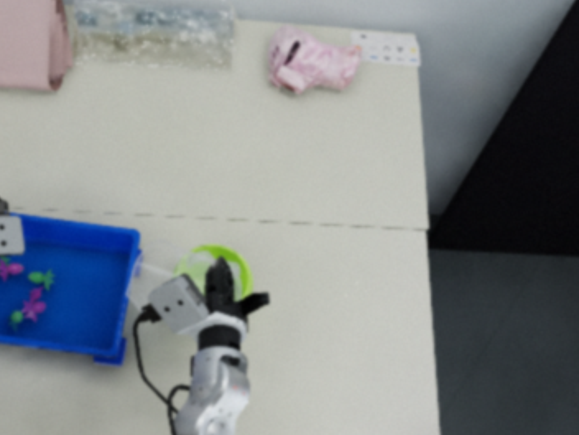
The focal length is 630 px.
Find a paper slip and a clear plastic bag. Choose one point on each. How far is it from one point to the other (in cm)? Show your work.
Paper slip: at (375, 48), depth ≈ 118.8 cm
Clear plastic bag: at (135, 37), depth ≈ 111.7 cm
Offset across the image ≈ 43.5 cm
Depth offset = 118.8 - 111.7 = 7.1 cm
Total distance = sqrt(offset across the image^2 + depth offset^2) = sqrt(43.5^2 + 7.1^2) = 44.1 cm
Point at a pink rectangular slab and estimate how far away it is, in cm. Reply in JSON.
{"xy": [38, 56], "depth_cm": 105.8}
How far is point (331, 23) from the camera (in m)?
1.204
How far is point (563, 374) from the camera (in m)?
1.840
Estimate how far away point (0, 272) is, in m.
0.945
